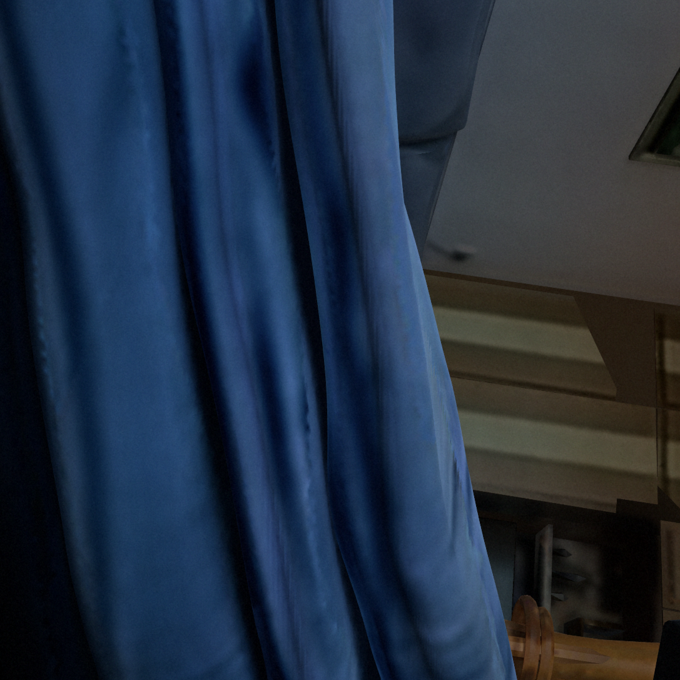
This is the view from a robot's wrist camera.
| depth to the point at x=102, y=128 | 15.0cm |
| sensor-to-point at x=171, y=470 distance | 17.4cm |
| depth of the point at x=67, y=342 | 16.0cm |
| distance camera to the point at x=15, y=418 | 16.1cm |
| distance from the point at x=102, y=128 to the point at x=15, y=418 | 5.8cm |
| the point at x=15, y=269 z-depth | 15.7cm |
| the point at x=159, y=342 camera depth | 16.7cm |
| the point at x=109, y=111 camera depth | 15.0cm |
